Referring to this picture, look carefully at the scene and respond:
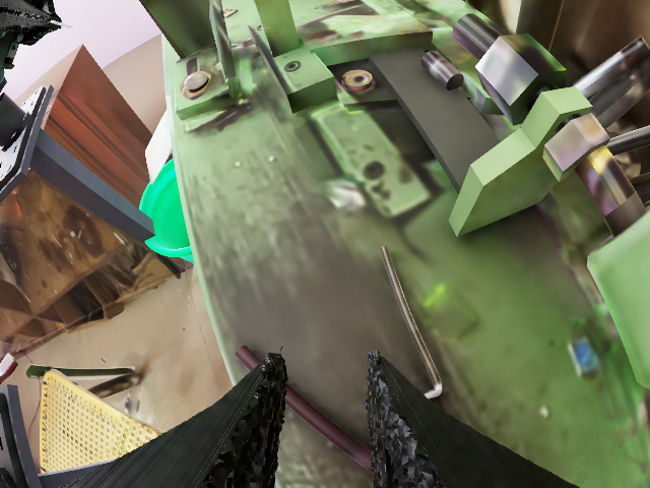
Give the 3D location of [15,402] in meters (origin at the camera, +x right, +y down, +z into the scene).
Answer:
(-0.267, 0.136, 0.149)

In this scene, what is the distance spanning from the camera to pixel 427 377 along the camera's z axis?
12.6 cm

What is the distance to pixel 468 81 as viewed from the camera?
16.7cm

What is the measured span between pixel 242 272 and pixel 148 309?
1.04 m

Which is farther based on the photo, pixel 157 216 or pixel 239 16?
pixel 157 216

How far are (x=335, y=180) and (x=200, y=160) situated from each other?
95 millimetres

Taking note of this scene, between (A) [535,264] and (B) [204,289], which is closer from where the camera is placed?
(A) [535,264]

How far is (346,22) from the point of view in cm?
18.9

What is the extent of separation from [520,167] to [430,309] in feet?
0.25

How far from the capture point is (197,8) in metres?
0.19

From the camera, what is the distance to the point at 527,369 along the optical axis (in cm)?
11.7

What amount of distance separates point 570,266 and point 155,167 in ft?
0.99

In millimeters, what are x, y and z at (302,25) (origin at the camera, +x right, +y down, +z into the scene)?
(-17, -164, 196)

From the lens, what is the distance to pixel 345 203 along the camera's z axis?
0.16m

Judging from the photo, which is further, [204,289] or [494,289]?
[204,289]

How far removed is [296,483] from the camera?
4.58 inches

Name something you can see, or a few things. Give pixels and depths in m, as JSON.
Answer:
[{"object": "dark reddish-brown rod", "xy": [291, 401], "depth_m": 0.124}, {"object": "washer", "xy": [359, 80], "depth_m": 0.182}, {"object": "thin bent metal rod", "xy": [414, 333], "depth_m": 0.130}]

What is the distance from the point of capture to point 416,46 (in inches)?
7.28
